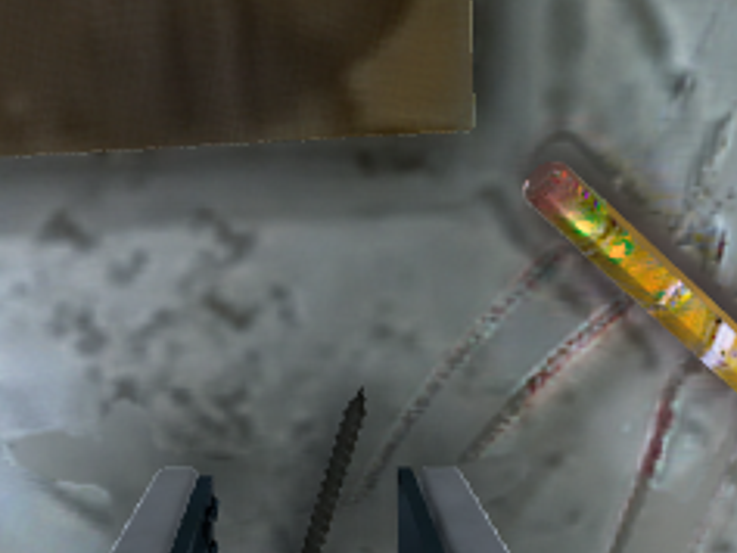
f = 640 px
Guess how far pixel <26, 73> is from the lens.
6.7cm

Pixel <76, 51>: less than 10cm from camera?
Yes

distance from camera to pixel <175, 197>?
9.3cm

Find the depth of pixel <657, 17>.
9.0cm

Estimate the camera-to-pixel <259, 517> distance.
11.9cm

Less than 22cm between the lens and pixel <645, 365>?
Yes

